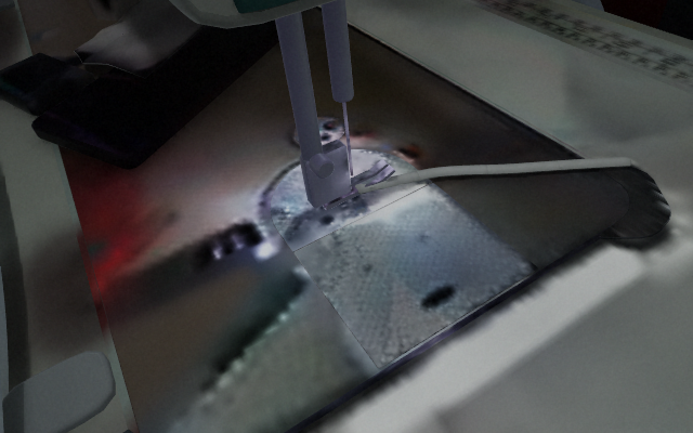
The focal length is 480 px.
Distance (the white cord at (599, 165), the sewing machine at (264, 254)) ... 12.8 cm
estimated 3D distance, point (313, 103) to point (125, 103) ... 13.8 cm
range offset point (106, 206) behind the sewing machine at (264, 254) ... 2.7 cm
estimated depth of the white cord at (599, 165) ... 18.0 cm
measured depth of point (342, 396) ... 12.8 cm
